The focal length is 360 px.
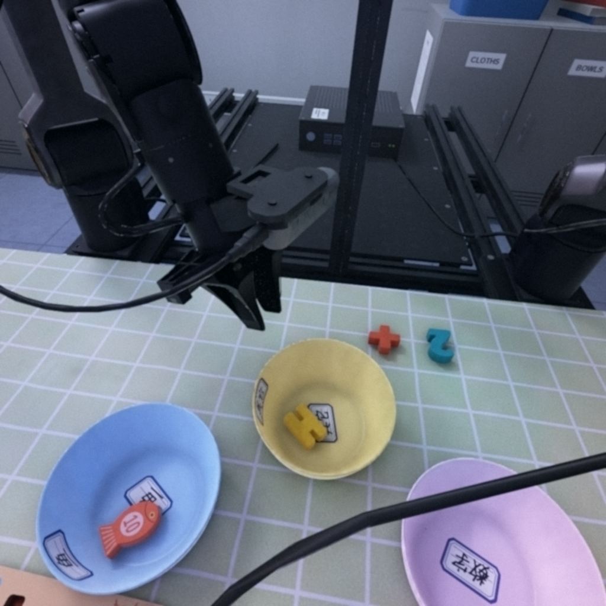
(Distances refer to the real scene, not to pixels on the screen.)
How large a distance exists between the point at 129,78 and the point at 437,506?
0.260m

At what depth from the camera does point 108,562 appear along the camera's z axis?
0.249 meters

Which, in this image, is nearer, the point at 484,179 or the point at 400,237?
the point at 400,237

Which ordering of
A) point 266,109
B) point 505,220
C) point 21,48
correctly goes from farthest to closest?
1. point 266,109
2. point 505,220
3. point 21,48

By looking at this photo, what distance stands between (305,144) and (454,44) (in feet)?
3.492

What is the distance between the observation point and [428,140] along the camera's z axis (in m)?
0.911

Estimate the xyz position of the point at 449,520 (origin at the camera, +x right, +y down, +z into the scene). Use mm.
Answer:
(112, 166, 277)

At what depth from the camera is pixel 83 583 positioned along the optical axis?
0.707 feet

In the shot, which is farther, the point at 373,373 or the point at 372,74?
the point at 372,74

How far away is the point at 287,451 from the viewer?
0.307 m

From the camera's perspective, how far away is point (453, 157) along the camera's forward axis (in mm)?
800

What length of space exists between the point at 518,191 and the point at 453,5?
868mm

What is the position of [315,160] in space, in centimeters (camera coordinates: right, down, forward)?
(2.8, -31.6, 80.5)

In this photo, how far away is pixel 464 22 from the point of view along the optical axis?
4.495ft

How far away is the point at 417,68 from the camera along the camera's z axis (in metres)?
1.809

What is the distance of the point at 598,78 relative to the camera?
1.439 m

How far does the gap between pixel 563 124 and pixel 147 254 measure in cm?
185.2
